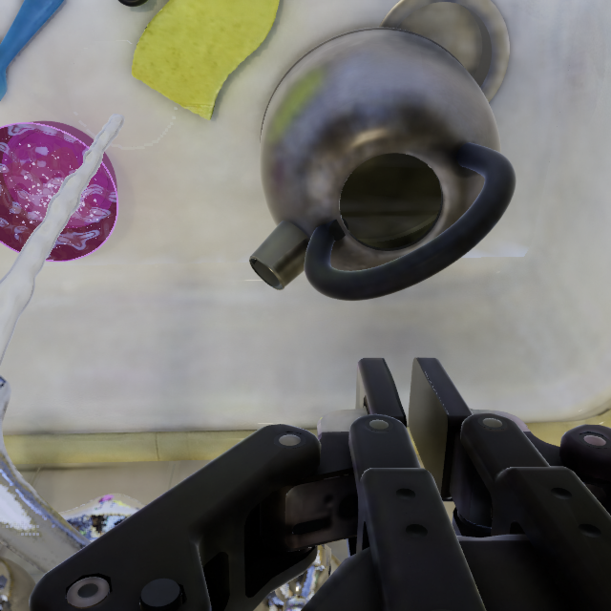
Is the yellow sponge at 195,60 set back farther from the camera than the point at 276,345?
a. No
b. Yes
a. No

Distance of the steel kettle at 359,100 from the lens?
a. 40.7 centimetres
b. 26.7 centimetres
a. 40.7 centimetres

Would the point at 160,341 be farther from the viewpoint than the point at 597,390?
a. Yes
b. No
a. Yes

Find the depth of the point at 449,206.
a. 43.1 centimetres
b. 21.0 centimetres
a. 43.1 centimetres

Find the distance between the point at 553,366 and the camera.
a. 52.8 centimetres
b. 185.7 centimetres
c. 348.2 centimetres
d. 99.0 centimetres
a. 52.8 centimetres

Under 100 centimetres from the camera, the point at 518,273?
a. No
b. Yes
b. Yes

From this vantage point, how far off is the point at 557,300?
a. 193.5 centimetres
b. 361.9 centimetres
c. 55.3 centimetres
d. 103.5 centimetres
c. 55.3 centimetres

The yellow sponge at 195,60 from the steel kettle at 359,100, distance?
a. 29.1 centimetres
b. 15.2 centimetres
b. 15.2 centimetres

